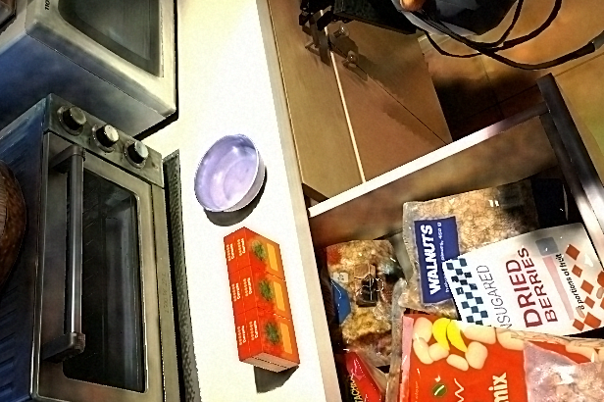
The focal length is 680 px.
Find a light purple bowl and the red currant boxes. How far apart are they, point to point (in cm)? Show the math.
Light purple bowl: pixel (241, 177), depth ≈ 98.5 cm
Red currant boxes: pixel (252, 285), depth ≈ 80.6 cm
Gap in the image plane ≈ 12.6 cm
Depth gap = 98.5 − 80.6 = 17.9 cm
Straight-line distance = √(gap in the image plane² + depth gap²) = √(12.6² + 17.9²) = 21.9 cm
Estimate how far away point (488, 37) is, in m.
1.894
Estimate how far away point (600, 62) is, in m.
1.664
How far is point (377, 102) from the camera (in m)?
1.398
